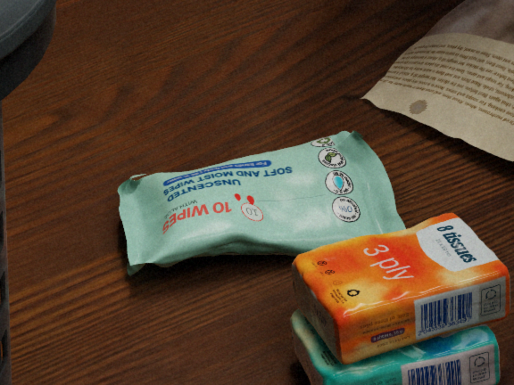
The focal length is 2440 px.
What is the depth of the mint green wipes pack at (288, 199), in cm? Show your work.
Physical size ~ 11.7 cm
Endpoints: (125, 234), (388, 179)
Size in the image = sqrt((388 - 125)**2 + (234 - 179)**2) = 269 px
Depth = focal length * physical size / size in the image = 2440 * 11.7 / 269 = 106.1 cm
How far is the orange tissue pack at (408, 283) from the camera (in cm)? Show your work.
Physical size ~ 7.9 cm
Endpoints: (303, 314), (497, 258)
Size in the image = sqrt((497 - 303)**2 + (314 - 258)**2) = 202 px
Depth = focal length * physical size / size in the image = 2440 * 7.9 / 202 = 95.4 cm
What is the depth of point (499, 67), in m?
1.11
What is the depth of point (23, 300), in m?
1.04
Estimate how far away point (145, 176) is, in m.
1.09
